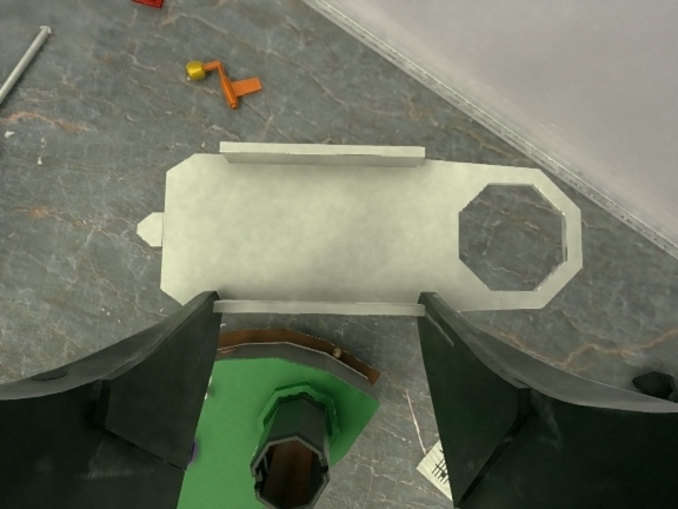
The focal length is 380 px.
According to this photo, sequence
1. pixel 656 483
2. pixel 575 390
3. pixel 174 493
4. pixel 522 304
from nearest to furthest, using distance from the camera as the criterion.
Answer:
pixel 656 483 < pixel 575 390 < pixel 174 493 < pixel 522 304

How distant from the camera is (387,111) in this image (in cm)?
43.3

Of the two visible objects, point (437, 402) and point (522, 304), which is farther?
point (522, 304)

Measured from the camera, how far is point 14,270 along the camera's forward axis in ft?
1.314

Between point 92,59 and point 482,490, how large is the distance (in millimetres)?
535

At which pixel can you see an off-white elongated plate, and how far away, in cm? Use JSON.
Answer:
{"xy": [345, 216], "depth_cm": 15.7}

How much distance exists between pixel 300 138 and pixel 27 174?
0.994 ft

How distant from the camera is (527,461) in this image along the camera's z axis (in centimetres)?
7.4

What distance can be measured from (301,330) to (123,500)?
1.068ft

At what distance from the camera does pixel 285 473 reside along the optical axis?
237mm

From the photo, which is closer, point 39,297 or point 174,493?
point 174,493

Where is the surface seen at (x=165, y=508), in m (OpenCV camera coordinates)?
(-0.048, 0.071, 0.105)

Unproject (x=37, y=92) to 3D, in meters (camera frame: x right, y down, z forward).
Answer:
(-0.339, -0.182, 0.419)

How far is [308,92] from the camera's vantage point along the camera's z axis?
432 millimetres

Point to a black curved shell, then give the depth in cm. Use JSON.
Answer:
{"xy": [306, 358], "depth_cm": 31.7}

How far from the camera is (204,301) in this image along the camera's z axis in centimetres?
13.3

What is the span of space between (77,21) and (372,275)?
498 millimetres

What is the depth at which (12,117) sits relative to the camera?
1.362 ft

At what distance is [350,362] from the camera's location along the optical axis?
374 mm
